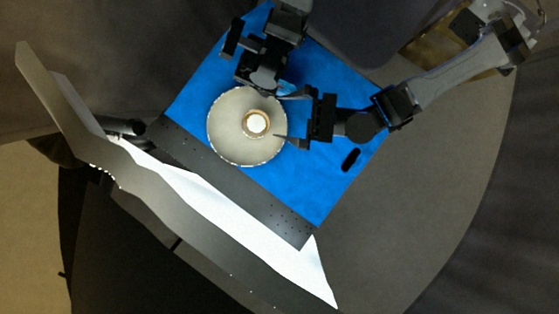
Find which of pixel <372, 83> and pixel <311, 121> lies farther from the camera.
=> pixel <372, 83>
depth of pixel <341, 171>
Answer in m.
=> 1.53
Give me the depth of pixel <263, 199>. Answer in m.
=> 1.52
